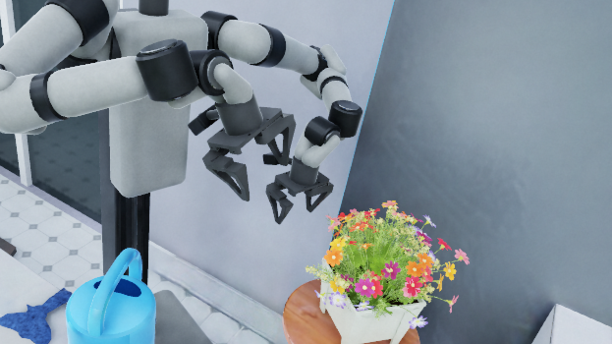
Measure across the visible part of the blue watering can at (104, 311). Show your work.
Real size ≈ 13.0 cm
Edge pixels: (65, 311), (155, 311)
Size in the image = 155 − 65 = 90 px
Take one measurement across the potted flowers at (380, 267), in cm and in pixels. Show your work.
Real size ≈ 28.7 cm
Edge pixels: (367, 211), (398, 343)
Size in the image = √((398 − 367)² + (343 − 211)²) = 136 px
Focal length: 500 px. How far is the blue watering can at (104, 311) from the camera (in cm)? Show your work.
Depth = focal length × real size ÷ size in the image = 500 × 13.0 ÷ 90 = 72.2 cm
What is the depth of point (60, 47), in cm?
77.7
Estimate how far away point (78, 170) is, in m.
2.343
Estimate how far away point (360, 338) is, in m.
1.017
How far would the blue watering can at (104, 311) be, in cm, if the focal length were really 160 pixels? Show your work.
Depth = focal length × real size ÷ size in the image = 160 × 13.0 ÷ 90 = 23.1 cm
